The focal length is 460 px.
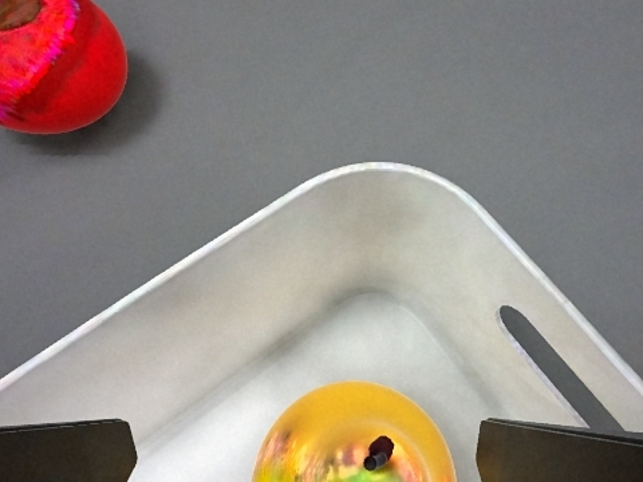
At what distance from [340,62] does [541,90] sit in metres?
0.12

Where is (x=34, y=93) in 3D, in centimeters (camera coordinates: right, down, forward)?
(-13.3, -6.9, 22.6)

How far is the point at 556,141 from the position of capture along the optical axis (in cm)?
24.5

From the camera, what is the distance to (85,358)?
14.2 cm

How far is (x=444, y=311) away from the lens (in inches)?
7.68

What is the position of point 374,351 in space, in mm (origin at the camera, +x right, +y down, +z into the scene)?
(25, 51, 213)

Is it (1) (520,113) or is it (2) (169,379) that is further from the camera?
(1) (520,113)

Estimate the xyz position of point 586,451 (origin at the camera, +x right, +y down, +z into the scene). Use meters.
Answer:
(0.031, 0.025, 0.052)

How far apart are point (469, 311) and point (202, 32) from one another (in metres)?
0.23

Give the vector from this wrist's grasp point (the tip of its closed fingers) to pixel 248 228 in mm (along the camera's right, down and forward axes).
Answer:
(-18, -46, 42)

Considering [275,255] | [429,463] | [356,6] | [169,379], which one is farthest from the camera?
[356,6]

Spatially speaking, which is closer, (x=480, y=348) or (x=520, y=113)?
(x=480, y=348)

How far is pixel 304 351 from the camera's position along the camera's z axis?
0.710ft

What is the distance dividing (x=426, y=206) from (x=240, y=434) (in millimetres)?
131

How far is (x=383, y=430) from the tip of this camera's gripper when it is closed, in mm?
36

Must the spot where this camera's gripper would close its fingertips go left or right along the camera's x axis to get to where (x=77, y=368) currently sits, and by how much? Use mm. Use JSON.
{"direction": "left", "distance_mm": 69}

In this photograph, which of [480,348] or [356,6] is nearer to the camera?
[480,348]

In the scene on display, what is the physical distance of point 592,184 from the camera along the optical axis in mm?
235

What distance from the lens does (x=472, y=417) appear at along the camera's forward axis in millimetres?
200

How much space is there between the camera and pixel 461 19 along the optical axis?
0.919 feet

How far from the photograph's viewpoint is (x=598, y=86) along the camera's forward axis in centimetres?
25.5

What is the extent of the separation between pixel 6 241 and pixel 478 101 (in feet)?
0.87

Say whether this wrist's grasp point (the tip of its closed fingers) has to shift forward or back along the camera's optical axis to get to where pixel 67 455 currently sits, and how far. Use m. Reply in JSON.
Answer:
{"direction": "back", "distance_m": 0.019}

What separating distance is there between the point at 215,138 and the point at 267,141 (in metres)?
0.03

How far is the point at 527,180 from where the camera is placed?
23.9cm

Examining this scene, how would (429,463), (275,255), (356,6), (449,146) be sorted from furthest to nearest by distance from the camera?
(356,6) → (449,146) → (275,255) → (429,463)

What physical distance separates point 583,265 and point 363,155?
126 mm
